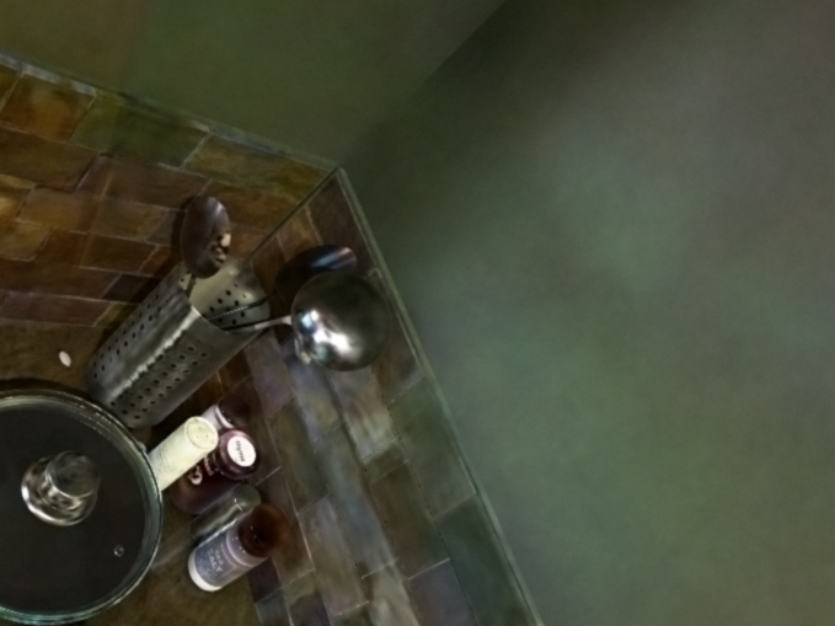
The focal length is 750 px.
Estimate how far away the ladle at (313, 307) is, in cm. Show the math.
Real size ~ 6.6 cm
Edge pixels: (300, 346), (327, 272)
Apparent size = sqrt((327 - 300)**2 + (346 - 272)**2) = 79 px
Distance from the camera = focal length * real size / apparent size = 750 * 6.6 / 79 = 62.7 cm
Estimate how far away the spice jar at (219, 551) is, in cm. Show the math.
Real size ~ 4.4 cm
Edge pixels: (210, 537), (236, 577)
Apparent size = sqrt((236 - 210)**2 + (577 - 537)**2) = 48 px
Distance from the camera = focal length * real size / apparent size = 750 * 4.4 / 48 = 68.8 cm
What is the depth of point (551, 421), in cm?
56.0
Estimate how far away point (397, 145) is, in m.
0.692
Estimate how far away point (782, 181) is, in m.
0.473
